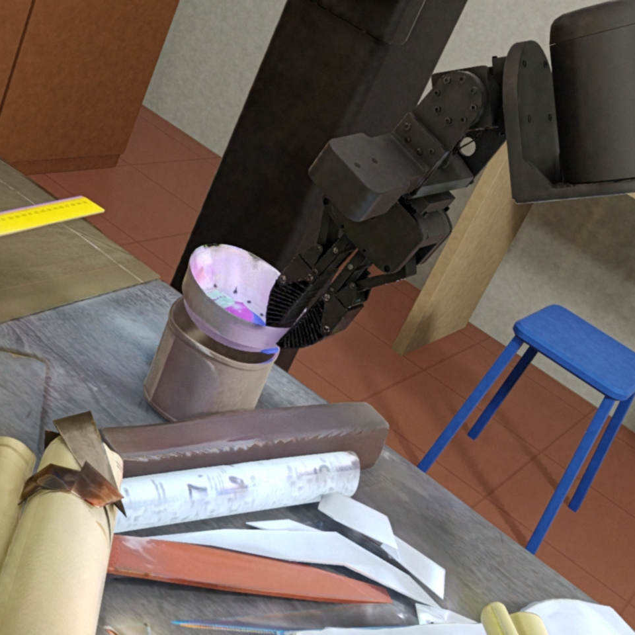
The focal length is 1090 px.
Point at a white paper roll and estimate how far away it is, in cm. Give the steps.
Position in the image: (316, 473)
Opposite edges: (231, 464), (239, 513)
Size in the image = sqrt((239 - 231)^2 + (513 - 464)^2) = 50 px
True size ≈ 3.7 cm
Depth = focal length * true size / size in the image = 1090 * 3.7 / 50 = 80.7 cm
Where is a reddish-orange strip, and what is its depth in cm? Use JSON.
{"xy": [163, 563], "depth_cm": 71.7}
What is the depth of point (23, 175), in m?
1.20
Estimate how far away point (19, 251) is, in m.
1.04
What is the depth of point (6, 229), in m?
1.07
